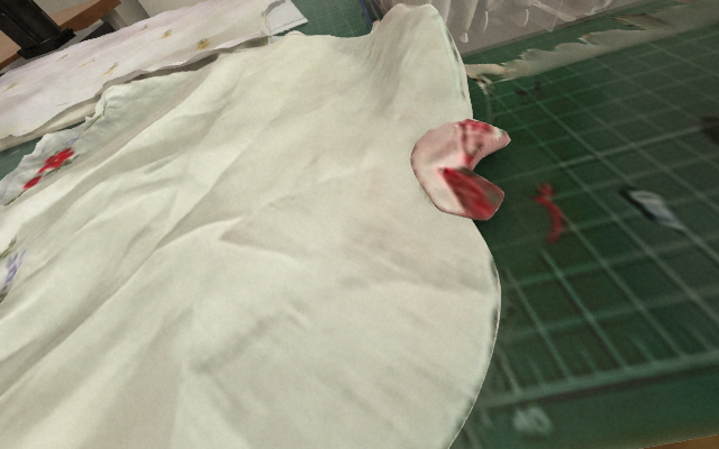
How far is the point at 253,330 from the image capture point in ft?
0.205

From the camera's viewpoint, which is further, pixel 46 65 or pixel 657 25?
pixel 46 65

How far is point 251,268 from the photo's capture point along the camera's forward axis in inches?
2.73

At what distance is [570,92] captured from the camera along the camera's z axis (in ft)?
0.295

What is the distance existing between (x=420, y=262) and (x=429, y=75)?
69 mm

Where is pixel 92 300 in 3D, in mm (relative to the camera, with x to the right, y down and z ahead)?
(-84, 24, 78)

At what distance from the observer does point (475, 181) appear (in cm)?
6.6

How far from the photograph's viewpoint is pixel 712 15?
3.83 inches

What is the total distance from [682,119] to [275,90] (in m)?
0.151

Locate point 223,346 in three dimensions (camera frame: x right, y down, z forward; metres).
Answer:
(-0.035, 0.031, 0.062)

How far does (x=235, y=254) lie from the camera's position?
2.83 inches

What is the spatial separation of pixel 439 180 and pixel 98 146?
0.614ft

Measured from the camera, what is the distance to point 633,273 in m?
0.055

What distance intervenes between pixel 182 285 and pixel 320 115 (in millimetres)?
80

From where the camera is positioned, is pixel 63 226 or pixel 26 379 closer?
pixel 26 379

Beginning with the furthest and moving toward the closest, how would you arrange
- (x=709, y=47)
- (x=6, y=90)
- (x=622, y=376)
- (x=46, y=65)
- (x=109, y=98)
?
(x=46, y=65) > (x=6, y=90) > (x=109, y=98) > (x=709, y=47) > (x=622, y=376)

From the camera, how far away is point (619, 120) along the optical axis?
0.078 metres

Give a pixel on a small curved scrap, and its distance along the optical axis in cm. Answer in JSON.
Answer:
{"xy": [456, 162], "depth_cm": 7.1}
